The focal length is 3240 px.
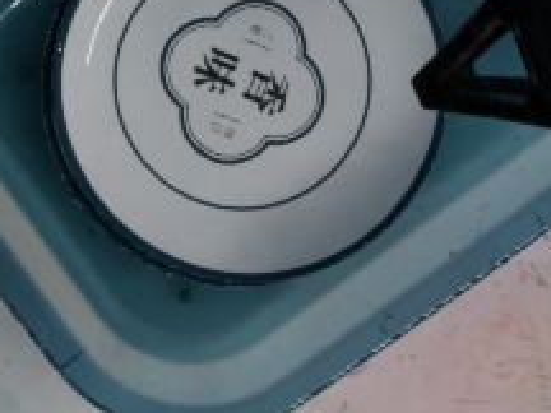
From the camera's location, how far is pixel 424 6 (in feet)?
4.822

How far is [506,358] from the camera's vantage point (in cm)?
151.1

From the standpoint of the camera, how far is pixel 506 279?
1.510 m

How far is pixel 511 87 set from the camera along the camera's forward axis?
137.8 cm

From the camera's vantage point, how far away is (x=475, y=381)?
1510 millimetres

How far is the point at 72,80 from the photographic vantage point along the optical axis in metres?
1.464

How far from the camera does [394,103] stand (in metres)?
1.481

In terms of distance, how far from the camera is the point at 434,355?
1.508 metres

